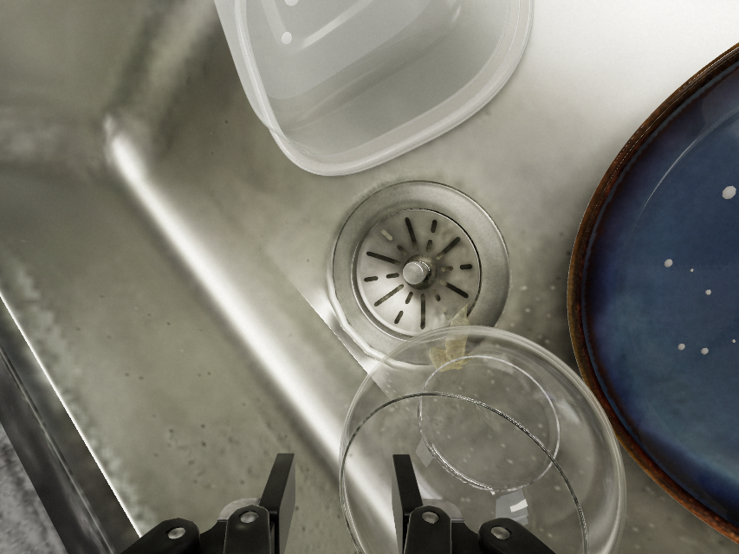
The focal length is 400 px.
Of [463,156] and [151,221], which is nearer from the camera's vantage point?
[463,156]

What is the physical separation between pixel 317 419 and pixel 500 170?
0.194 m

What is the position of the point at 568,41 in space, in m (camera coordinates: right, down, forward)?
(0.098, -0.116, 0.200)

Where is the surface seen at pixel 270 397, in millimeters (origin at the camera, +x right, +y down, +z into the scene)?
(-67, 82, 265)

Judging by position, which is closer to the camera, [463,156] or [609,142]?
[609,142]

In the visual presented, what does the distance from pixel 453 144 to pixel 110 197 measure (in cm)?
26.0

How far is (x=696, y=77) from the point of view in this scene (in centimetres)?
15.6

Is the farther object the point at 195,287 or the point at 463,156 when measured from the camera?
the point at 195,287

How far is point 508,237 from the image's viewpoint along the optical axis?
0.736ft

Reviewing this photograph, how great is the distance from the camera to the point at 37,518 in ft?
0.562

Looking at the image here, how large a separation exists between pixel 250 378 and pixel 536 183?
214 mm

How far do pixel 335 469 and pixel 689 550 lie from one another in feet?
0.609

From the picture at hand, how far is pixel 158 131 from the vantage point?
31.6cm

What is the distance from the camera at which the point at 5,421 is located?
183 mm

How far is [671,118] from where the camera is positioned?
16.4 cm

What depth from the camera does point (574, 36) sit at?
0.651 feet

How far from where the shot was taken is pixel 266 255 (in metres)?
0.287
